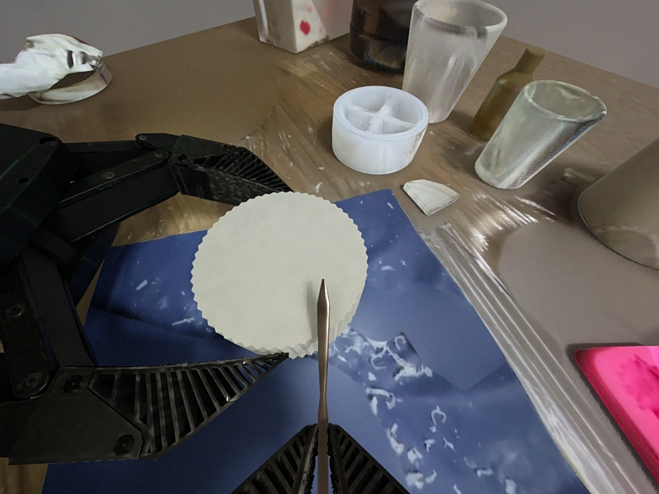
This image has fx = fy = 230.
Q: Determine if the end effector, advanced 40 cm along its pointing direction, would still be short of the white wedge.
A: no
Q: Determine if the end effector, advanced 2 cm along its pointing direction, would still be short of the white ribbed cylinder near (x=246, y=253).
A: yes
Q: Determine if the end effector, advanced 10 cm along its pointing direction, would still be short of the white round mold near (x=381, y=128).
A: yes
Q: Determine if the end effector, advanced 8 cm along its pointing direction, would still be short of the translucent glass container near (x=528, y=143).
A: yes
Q: how much left or right till im lined up with the white round mold near (x=381, y=128)
In centimeters, please. Positive means left.
A: -5.4
Q: Estimate the vertical offset, in the gripper's own frame, from the end-effector axis to the white round mold near (x=381, y=128). In centimeters, please. Use signs: + is down.
A: -15.6
